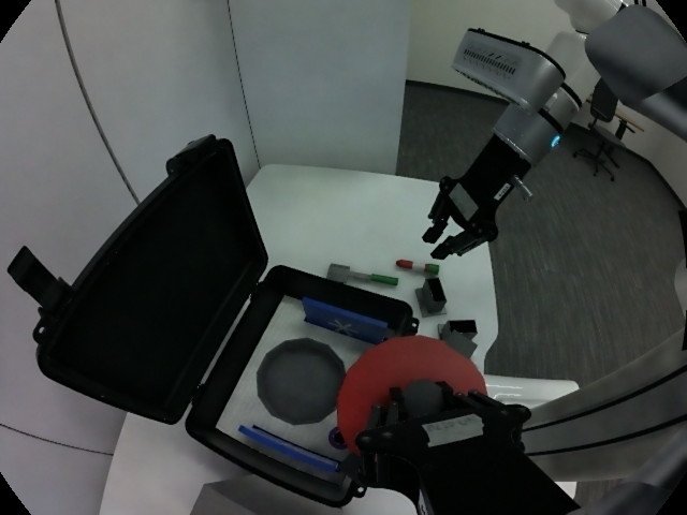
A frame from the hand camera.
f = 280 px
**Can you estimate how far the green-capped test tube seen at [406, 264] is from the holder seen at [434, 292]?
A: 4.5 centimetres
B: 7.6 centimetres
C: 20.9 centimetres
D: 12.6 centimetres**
B

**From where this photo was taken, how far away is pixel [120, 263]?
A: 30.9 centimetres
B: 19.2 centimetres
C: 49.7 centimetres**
B

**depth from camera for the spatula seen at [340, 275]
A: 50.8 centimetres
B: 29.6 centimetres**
A

